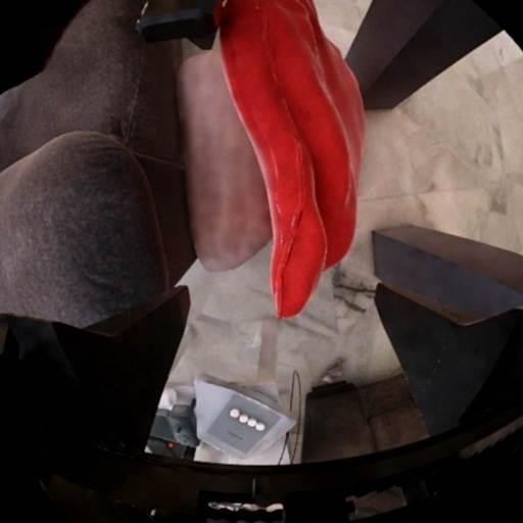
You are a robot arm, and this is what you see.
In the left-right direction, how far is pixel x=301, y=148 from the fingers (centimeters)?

It's 1.7cm right.

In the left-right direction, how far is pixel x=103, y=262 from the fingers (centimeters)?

It's 13.9cm left.

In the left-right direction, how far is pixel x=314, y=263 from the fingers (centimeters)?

It's 2.3cm right.

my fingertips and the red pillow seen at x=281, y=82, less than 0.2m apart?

Yes

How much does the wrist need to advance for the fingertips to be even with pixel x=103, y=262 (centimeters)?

About 6.5cm.

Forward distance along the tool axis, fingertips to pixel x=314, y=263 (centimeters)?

Still 5.0cm.

